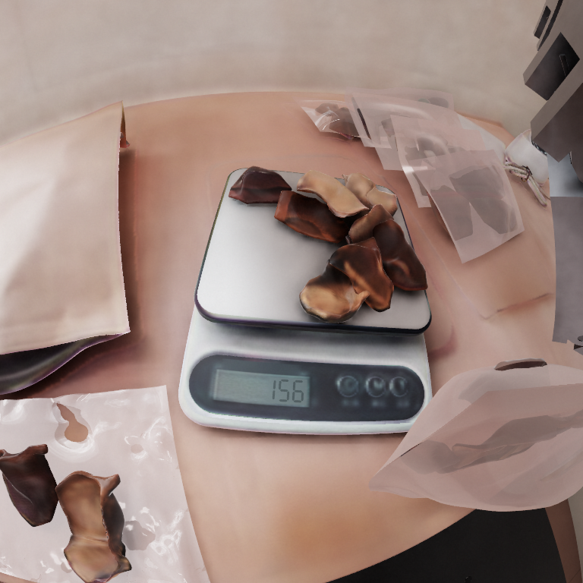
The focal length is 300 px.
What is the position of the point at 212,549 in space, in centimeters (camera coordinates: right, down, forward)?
(-3.7, 12.2, 10.0)

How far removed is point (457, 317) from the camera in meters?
0.190

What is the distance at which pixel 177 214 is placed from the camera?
0.211 m

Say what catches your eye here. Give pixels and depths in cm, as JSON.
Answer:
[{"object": "filled zip lock bag", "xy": [533, 411], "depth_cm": 3.5}]

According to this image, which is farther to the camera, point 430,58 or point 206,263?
point 430,58

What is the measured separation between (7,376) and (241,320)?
0.153 m

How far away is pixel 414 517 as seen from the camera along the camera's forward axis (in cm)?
11.6

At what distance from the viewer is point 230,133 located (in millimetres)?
287

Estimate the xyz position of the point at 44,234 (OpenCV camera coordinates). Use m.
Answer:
(-0.147, -0.034, 0.133)

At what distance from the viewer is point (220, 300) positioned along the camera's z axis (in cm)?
14.0

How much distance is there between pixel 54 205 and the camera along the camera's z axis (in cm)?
14.3

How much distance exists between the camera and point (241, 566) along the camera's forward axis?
9.7 cm

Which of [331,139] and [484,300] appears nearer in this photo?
[484,300]

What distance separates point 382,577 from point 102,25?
0.785 metres

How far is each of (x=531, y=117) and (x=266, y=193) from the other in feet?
2.644

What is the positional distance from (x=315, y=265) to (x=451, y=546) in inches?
16.55

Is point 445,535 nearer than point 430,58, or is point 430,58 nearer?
point 445,535

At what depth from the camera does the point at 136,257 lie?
0.608 feet
